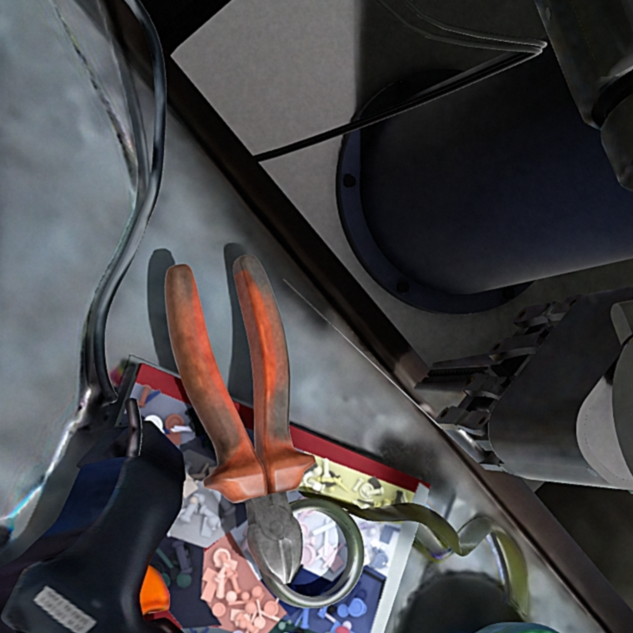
For this image, is the camera closer to point (266, 476) or not, when compared with point (580, 11)? Reply YES or NO.
NO
Of point (361, 217) and the dark cable seen at (101, 377), which has the smaller depth?
dark cable seen at (101, 377)
Camera-wise, the black glue gun seen at (102, 572) or point (423, 117), which is closer?
black glue gun seen at (102, 572)
